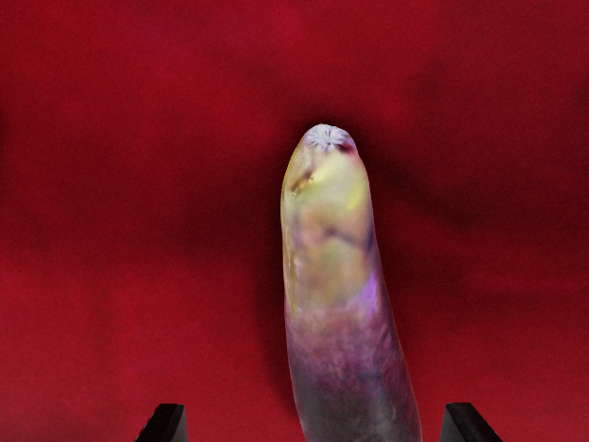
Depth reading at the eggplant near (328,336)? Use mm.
The camera sees the eggplant near (328,336) at a depth of 155 millimeters.
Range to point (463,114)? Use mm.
Measured from the camera, point (463,114) is 146 millimeters away.
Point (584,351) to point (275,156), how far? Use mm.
The distance of point (584,351) from point (275,156) is about 138 millimeters.
